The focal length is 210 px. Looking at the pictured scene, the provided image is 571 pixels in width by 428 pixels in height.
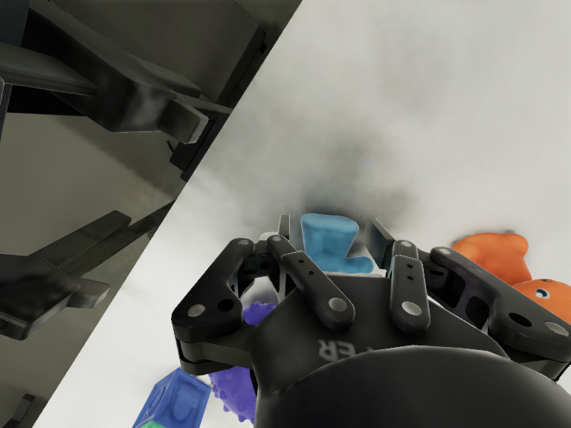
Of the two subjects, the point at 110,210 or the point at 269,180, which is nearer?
the point at 269,180

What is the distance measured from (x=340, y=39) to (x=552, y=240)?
0.234 metres

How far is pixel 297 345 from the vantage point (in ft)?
0.217

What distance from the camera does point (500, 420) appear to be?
30 mm

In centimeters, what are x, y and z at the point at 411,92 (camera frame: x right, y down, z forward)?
(8.5, -8.2, 14.4)

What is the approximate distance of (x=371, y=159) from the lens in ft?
0.531

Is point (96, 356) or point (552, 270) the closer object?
point (552, 270)

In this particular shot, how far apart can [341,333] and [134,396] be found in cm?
38.6

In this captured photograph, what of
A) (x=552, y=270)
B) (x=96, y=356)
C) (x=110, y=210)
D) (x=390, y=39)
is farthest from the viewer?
(x=110, y=210)

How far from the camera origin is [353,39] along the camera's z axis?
13.5cm

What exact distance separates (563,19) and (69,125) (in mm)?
1321

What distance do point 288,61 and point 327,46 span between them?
0.085 feet

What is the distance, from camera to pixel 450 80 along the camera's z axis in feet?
0.462

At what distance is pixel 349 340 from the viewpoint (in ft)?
0.224

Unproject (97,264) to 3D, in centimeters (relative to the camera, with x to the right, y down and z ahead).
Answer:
(-18.7, 5.0, 21.3)

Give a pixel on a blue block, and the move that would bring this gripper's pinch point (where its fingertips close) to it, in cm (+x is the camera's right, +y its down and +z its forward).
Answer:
(186,407), offset (-14.5, 21.3, 7.2)

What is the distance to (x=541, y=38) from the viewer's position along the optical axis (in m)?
0.130

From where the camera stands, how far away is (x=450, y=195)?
6.66 inches
